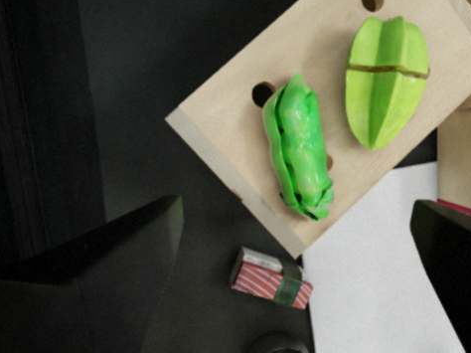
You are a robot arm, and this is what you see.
The separation between the fingertips and the light green toy vegetable near (383, 49) measures 133 mm.
The sideways correction needed to align the end effector with the spot at pixel (315, 122) is 18 mm to the right.
Pointing the TCP at the green toy food near (385, 108) means moving it in the image up.
